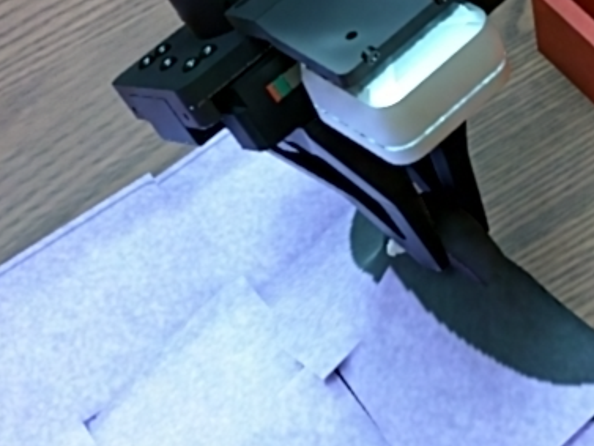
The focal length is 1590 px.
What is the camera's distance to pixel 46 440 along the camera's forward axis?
1.922ft

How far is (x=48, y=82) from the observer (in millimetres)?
708

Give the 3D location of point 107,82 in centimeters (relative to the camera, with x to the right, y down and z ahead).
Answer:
(-8.1, -6.1, 70.1)

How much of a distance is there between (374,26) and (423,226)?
10.6 centimetres

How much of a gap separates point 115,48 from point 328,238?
0.169 meters

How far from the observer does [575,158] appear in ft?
2.049

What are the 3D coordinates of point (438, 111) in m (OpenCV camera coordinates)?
(0.035, -0.027, 0.388)

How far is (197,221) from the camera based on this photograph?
0.630 meters

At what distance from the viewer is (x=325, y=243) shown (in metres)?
0.595

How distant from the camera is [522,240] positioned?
607mm

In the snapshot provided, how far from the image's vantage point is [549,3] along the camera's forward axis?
623mm

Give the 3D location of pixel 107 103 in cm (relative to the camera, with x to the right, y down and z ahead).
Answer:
(-8.1, -5.2, 69.3)

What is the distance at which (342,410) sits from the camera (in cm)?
52.3

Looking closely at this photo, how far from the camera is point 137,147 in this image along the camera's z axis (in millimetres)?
675
